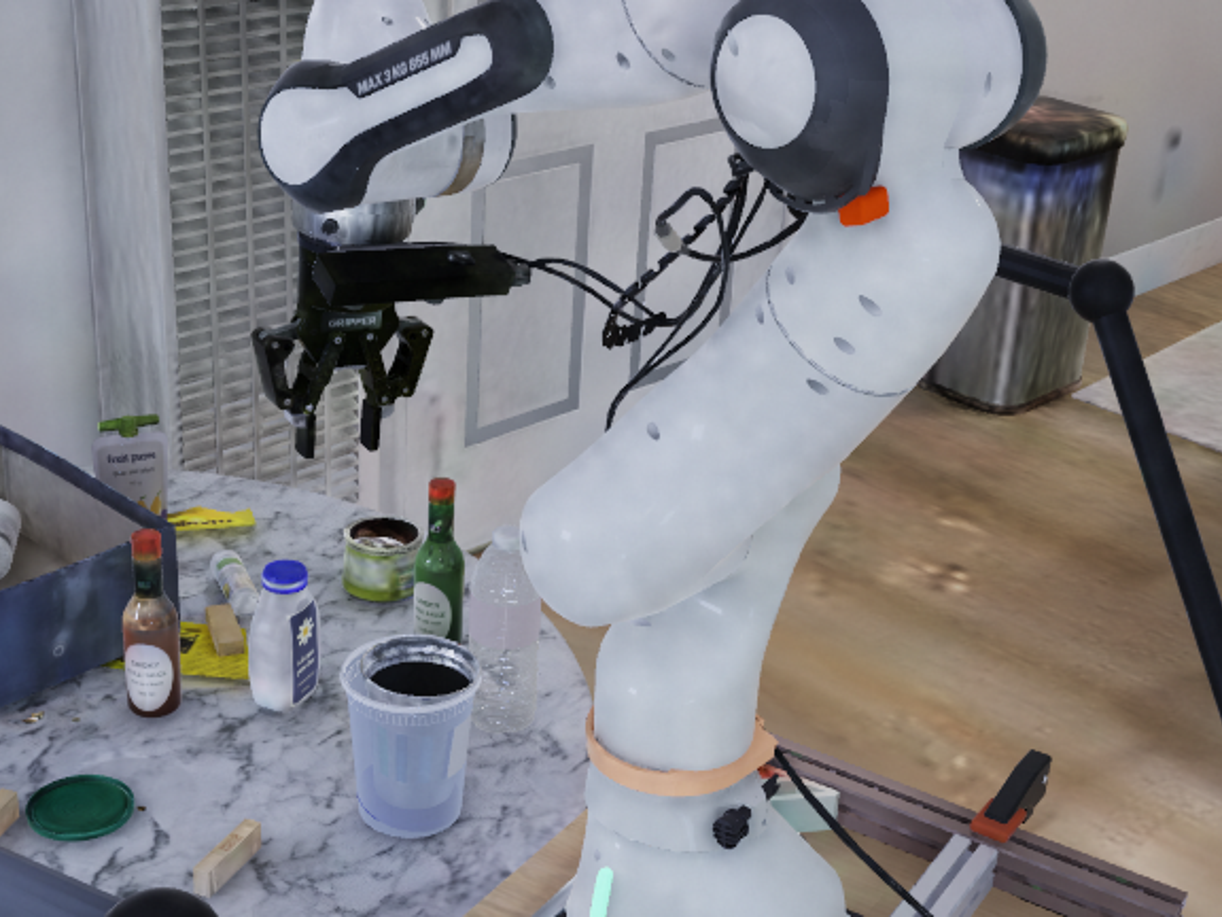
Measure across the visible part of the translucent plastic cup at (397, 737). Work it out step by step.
Real size: about 9.8 cm
Edges: (352, 744), (470, 727)
Apparent size = sqrt((470 - 352)^2 + (744 - 727)^2) = 119 px
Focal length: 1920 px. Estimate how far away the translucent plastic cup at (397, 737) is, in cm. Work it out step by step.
Depth = focal length * real size / apparent size = 1920 * 9.8 / 119 = 158.1 cm
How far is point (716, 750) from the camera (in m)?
1.27
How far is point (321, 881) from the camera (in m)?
1.55
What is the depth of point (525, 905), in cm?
146.1
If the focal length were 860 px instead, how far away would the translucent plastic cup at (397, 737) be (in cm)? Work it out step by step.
Depth = focal length * real size / apparent size = 860 * 9.8 / 119 = 70.8 cm
